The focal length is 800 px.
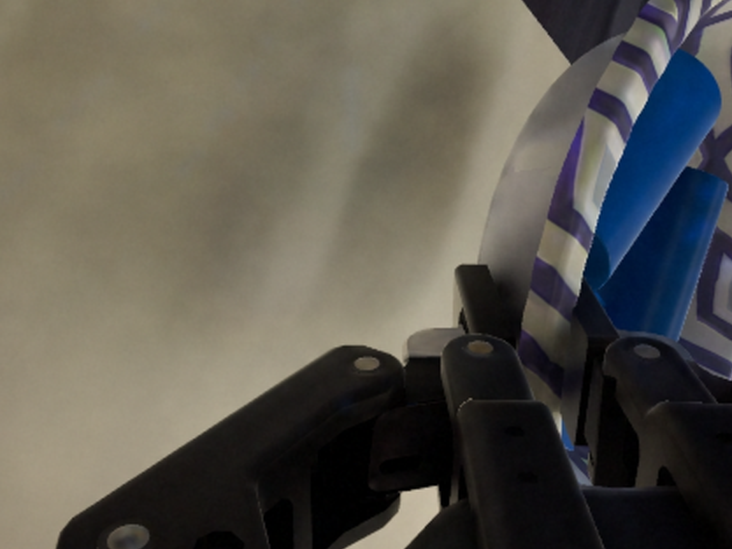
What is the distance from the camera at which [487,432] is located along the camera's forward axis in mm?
98

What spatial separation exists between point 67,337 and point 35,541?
46 millimetres

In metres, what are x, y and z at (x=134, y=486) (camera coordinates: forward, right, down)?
(0.094, -0.027, 0.025)

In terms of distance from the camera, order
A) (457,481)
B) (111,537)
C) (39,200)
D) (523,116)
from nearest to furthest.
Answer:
(111,537) → (457,481) → (39,200) → (523,116)

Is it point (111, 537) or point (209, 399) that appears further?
point (209, 399)

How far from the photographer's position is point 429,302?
0.27 metres

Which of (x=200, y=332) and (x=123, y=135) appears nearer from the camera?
(x=123, y=135)

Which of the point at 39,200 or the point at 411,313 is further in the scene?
the point at 411,313

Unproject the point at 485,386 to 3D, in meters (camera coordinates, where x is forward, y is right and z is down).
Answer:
(0.116, 0.017, 0.016)

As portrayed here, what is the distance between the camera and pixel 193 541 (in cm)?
8.6

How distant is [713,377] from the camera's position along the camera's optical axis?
0.13m

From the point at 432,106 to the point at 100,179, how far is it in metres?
0.11

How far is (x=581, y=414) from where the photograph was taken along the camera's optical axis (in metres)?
0.14

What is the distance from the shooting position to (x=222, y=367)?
200mm

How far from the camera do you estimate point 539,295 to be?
143mm

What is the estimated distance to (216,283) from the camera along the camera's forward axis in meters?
0.19

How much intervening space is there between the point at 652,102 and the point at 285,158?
0.09m

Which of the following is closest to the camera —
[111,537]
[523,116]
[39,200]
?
[111,537]

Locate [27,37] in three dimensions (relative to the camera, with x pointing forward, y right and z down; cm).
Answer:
(14.0, -6.0, -4.2)

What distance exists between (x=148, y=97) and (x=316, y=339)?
0.292 feet

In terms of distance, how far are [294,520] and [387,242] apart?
0.14 metres

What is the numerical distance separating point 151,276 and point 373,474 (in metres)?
0.08

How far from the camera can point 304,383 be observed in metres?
0.12
